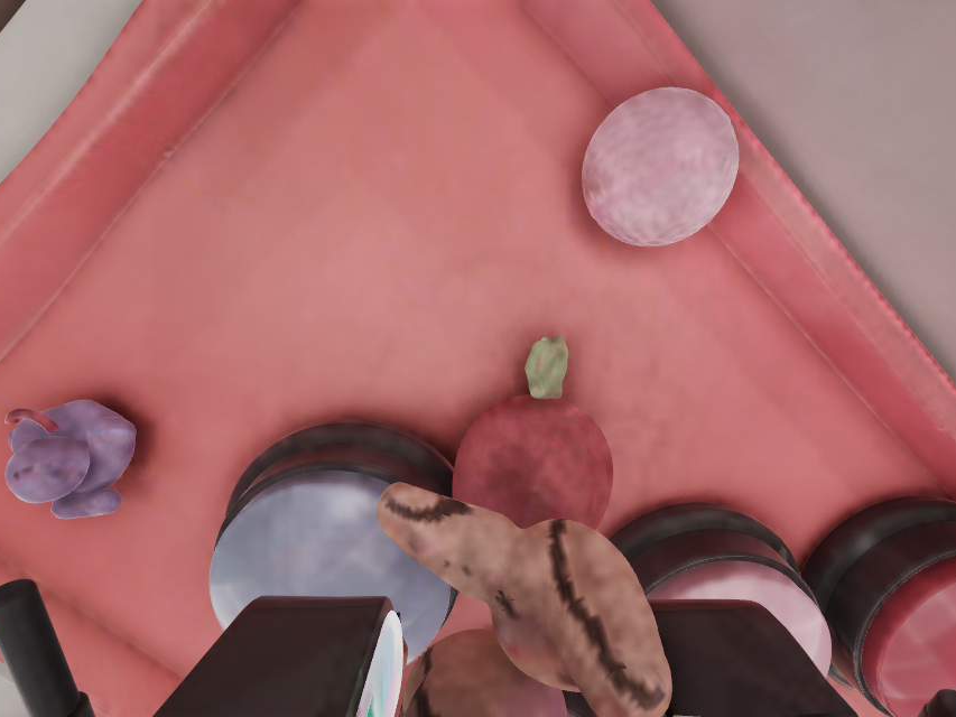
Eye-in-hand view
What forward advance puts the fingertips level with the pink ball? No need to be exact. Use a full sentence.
The axial distance from the jaws to the pink ball is 4 centimeters.
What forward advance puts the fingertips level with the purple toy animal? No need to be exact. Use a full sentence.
The axial distance from the jaws to the purple toy animal is 4 centimeters.
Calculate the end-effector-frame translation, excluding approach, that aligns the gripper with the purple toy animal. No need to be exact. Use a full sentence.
Depth aside, aligning with the purple toy animal needs a move of 12 centimeters left and 1 centimeter up.
